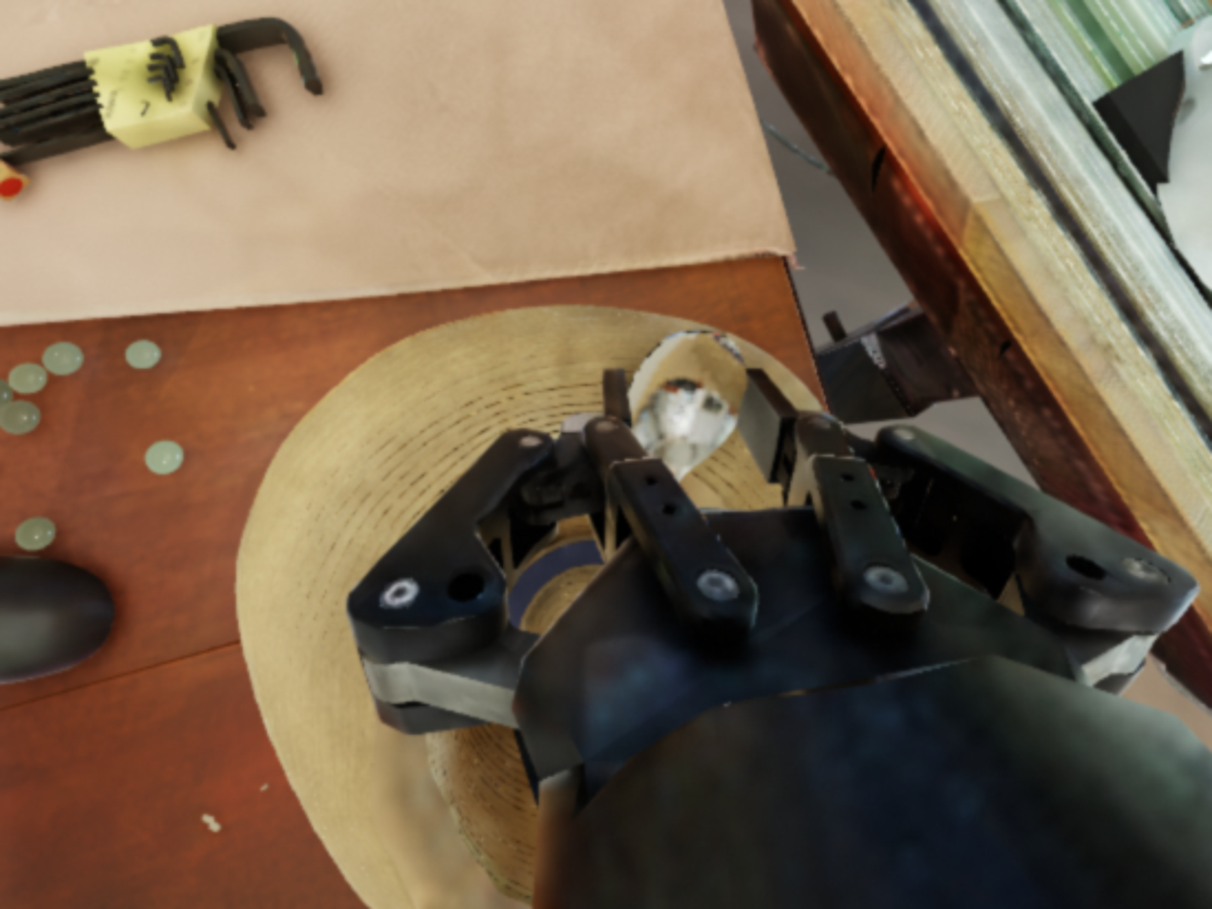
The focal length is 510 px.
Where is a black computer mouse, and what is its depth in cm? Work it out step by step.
Pixel: (49, 603)
Edge pixels: (11, 553), (11, 681)
Size in pixels = 681 - 553 = 128 px
True size ≈ 6.5 cm
Depth = focal length · true size / size in pixels = 510 · 6.5 / 128 = 25.9 cm
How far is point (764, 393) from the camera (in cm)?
15.0
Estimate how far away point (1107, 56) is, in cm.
28.0
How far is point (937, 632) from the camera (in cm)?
7.6
